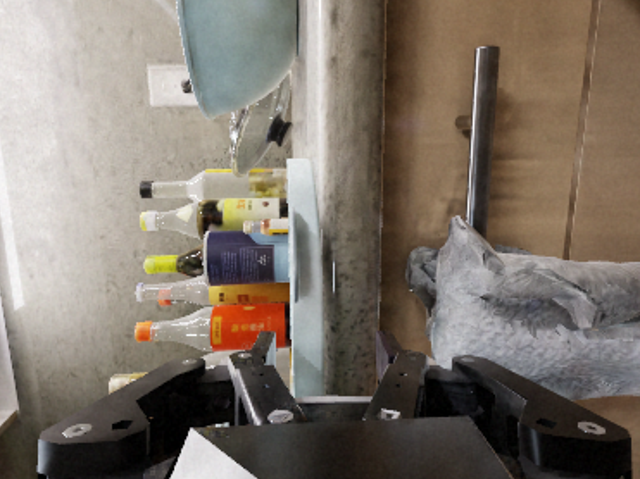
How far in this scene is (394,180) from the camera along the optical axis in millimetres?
239

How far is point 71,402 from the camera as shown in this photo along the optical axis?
0.878m

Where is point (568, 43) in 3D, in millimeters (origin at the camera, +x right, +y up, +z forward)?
(145, 116, 227)

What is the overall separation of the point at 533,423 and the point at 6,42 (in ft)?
3.065

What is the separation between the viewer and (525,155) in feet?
0.794

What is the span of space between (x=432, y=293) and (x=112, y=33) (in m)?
0.752

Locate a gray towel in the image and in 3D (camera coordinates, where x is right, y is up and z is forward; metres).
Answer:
[575,324], at (0.135, -0.042, 0.217)

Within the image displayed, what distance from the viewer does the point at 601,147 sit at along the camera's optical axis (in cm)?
24.4

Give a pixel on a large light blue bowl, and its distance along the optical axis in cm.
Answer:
(244,16), 31.7 cm

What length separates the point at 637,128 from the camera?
0.796 ft

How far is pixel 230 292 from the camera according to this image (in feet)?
2.178

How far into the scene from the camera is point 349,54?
186mm

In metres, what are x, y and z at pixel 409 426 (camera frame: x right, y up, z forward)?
(0.014, -0.029, 0.067)

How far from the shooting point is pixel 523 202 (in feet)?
0.820
